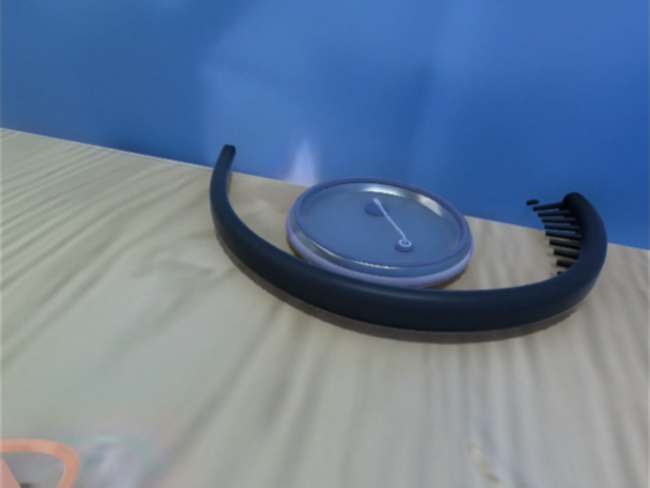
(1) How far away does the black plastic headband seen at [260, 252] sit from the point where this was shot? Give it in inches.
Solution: ~4.3 inches
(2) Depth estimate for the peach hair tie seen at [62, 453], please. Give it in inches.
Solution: ~2.6 inches
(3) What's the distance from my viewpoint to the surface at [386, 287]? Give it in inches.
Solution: ~3.9 inches
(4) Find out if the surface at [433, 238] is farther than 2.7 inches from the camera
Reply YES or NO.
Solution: YES
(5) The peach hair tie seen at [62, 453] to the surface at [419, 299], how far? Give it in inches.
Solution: ~2.8 inches
